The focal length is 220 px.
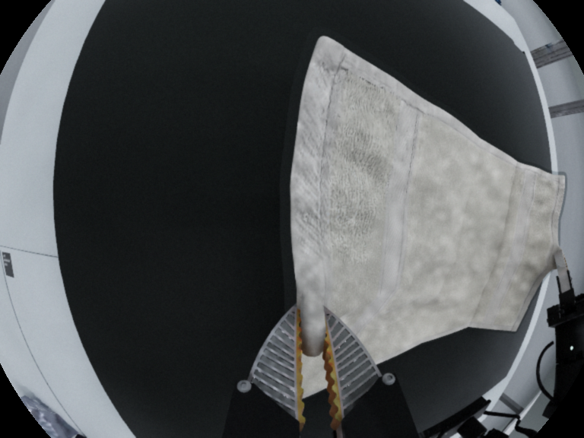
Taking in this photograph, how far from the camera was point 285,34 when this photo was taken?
0.621 feet

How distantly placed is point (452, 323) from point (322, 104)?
34.1 cm

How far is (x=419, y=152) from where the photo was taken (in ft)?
0.42

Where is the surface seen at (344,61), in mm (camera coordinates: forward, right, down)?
(83, 24, -71)

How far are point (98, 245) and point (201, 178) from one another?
14.7 cm

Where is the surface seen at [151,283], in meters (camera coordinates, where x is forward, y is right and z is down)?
(0.194, -0.144, 0.066)

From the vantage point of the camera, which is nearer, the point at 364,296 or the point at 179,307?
the point at 364,296

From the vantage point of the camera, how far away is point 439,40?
0.705 ft

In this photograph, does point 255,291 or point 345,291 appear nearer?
point 345,291

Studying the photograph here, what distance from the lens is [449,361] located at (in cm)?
26.5

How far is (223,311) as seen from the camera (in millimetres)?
206

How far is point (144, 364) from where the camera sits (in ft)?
0.65

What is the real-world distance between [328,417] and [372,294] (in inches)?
10.70

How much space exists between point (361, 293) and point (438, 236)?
0.10 metres

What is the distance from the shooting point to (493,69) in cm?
23.5

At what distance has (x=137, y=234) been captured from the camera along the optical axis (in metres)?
0.19

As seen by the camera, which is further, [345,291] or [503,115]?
[503,115]
